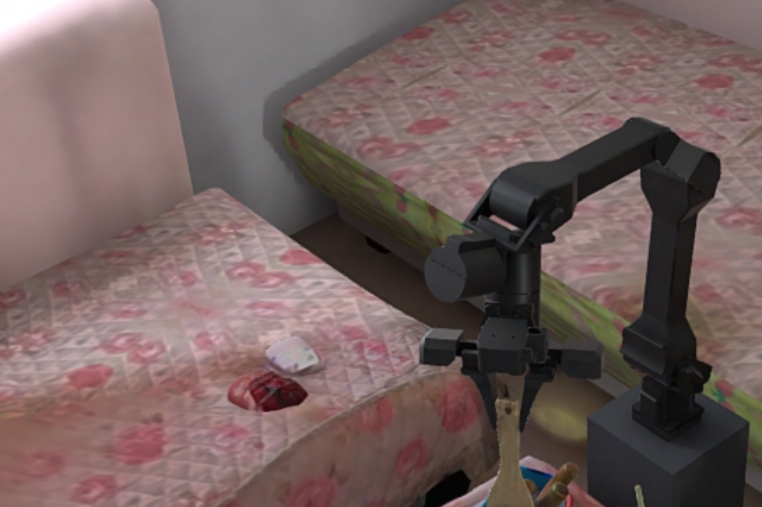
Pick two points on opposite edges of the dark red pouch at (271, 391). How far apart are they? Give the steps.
True size ~ 12.2 cm
Opposite edges: (227, 391), (307, 391)
Size in the image = 307 - 227 = 80 px
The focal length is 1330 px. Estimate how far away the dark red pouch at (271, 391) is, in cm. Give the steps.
Distance = focal length * true size / size in the image = 1330 * 12.2 / 80 = 202.8 cm
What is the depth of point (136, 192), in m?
2.44
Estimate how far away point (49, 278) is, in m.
2.38
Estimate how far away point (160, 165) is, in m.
2.45
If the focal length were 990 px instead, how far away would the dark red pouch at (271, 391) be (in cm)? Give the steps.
Distance = focal length * true size / size in the image = 990 * 12.2 / 80 = 151.0 cm
